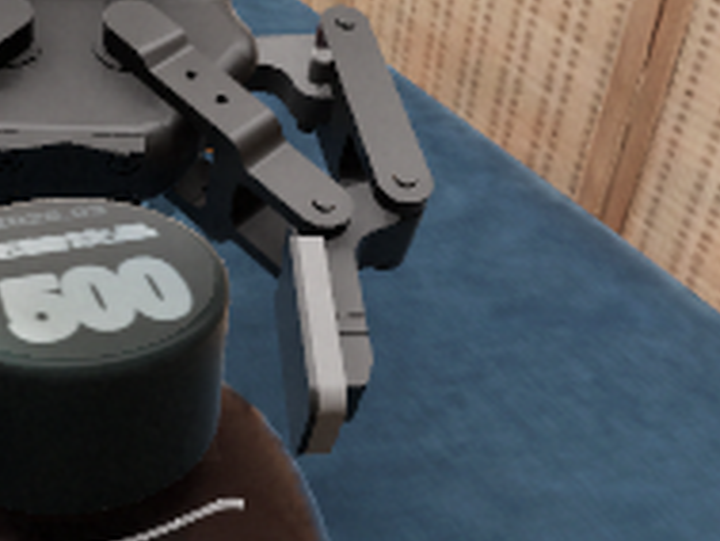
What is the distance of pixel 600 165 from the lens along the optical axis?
3.340 feet

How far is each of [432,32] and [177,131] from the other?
1.002 metres

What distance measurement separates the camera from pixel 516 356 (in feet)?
1.399

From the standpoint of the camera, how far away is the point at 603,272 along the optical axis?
1.596 feet

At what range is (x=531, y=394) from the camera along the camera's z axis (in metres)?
0.408

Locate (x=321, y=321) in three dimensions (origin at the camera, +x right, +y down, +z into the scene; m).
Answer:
(-0.007, 0.009, 0.207)

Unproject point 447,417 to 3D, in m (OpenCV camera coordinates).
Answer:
(0.030, 0.050, 0.391)

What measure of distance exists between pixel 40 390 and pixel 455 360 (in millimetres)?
337

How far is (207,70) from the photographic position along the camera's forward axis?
9.09 inches

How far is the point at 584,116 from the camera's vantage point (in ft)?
3.374

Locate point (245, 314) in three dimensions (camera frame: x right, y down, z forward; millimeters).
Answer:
(-43, 16, 426)

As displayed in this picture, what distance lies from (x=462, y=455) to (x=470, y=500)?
0.021m

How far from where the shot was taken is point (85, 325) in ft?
0.304

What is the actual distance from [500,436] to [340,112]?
0.175 meters

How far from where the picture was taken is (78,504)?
96 mm

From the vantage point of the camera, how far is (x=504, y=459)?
37.7 cm
